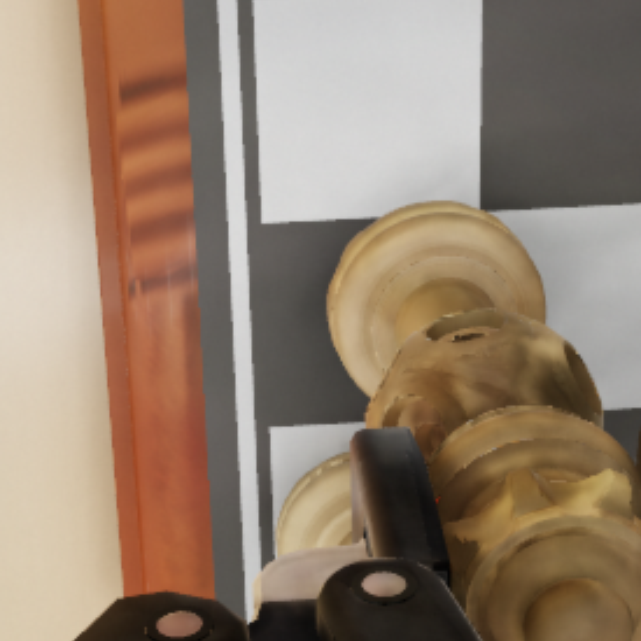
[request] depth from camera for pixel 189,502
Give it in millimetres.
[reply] About 264 mm
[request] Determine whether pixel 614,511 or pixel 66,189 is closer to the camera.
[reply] Pixel 614,511
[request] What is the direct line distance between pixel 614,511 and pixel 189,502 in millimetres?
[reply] About 134 mm
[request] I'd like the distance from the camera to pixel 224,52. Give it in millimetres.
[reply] About 239 mm
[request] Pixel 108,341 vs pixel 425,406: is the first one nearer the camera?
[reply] No
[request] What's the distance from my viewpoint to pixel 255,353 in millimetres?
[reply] About 255 mm
